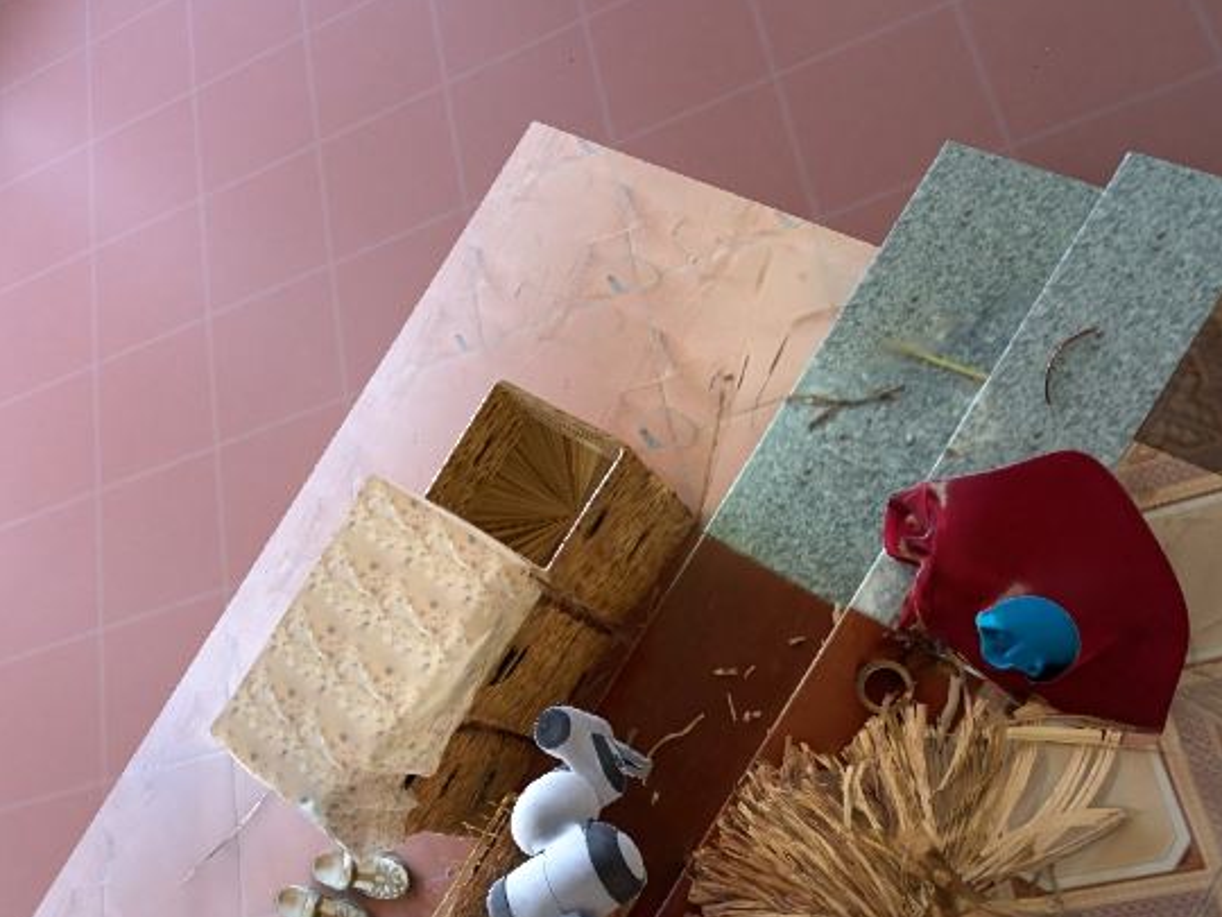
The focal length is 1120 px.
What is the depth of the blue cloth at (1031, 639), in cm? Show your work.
Actual size ≈ 13.9 cm
Edge pixels: (982, 649), (1077, 631)
Size in pixels = √((1077 - 982)² + (649 - 631)²) = 97 px
Distance from the camera = focal length × actual size / size in pixels = 1120 × 13.9 / 97 = 160.5 cm
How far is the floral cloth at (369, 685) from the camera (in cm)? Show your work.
Actual size ≈ 56.6 cm
Edge pixels: (294, 805), (470, 525)
Size in pixels = √((470 - 294)² + (805 - 525)²) = 331 px
Distance from the camera = focal length × actual size / size in pixels = 1120 × 56.6 / 331 = 191.5 cm
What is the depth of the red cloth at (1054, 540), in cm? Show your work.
Actual size ≈ 39.9 cm
Edge pixels: (995, 692), (1088, 455)
Size in pixels = √((1088 - 995)² + (692 - 455)²) = 255 px
Distance from the camera = focal length × actual size / size in pixels = 1120 × 39.9 / 255 = 175.2 cm
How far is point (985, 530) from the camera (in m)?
1.75
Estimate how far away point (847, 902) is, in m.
1.69
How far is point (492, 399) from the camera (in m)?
2.15
